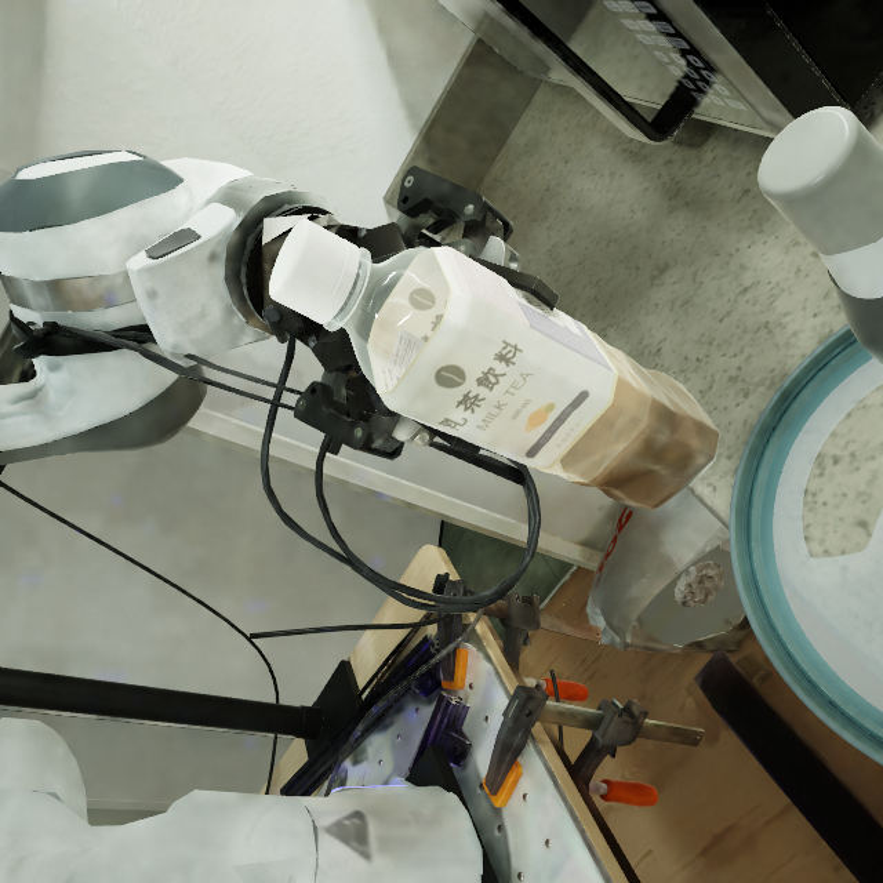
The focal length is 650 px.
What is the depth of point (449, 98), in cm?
80.7
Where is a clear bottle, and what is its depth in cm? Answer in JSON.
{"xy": [505, 391], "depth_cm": 25.7}
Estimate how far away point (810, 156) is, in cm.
18.7
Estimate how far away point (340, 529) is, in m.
1.96
